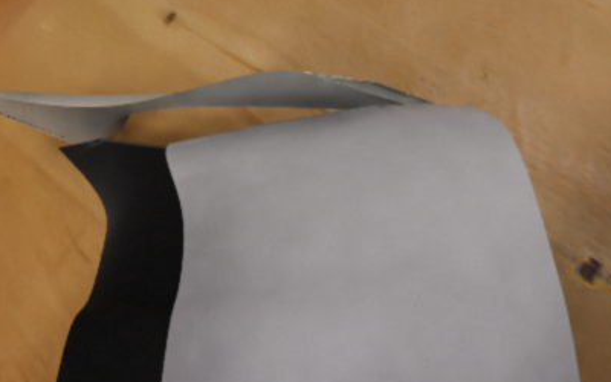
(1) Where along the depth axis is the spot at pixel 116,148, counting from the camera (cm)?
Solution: 13.9
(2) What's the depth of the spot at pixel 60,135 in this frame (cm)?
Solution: 17.2
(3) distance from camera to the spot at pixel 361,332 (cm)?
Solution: 7.9
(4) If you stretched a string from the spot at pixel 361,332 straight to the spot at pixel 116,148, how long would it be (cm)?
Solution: 9.1
